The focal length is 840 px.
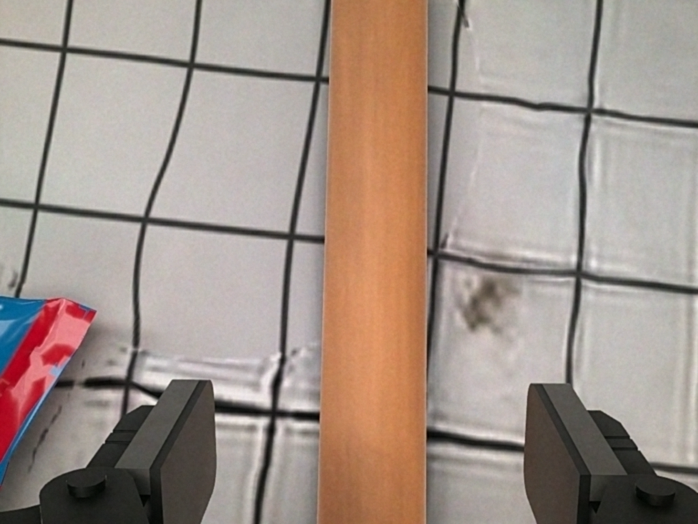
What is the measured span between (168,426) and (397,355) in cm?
7.9

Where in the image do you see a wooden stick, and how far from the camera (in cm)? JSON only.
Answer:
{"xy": [395, 100], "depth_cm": 21.1}

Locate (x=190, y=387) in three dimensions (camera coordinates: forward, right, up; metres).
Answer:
(0.147, -0.028, -0.022)

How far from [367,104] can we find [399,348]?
6.2 centimetres

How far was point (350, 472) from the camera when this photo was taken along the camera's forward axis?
0.194 m

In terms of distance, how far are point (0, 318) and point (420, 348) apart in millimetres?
102

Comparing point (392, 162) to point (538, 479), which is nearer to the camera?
point (538, 479)

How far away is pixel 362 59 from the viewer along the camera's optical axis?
214 mm

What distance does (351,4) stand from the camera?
21.8 centimetres

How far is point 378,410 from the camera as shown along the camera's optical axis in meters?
0.196

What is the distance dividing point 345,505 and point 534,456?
6.1cm

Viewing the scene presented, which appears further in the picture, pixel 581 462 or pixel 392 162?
pixel 392 162

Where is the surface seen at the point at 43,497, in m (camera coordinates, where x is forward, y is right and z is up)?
(0.108, -0.039, -0.030)

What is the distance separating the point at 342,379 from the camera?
0.200 meters

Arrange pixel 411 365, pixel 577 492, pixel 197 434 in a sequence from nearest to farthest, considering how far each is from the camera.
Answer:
pixel 577 492 < pixel 197 434 < pixel 411 365

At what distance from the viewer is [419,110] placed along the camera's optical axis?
0.707 feet

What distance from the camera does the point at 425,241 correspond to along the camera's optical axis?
21.3 cm

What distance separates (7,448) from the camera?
201 mm
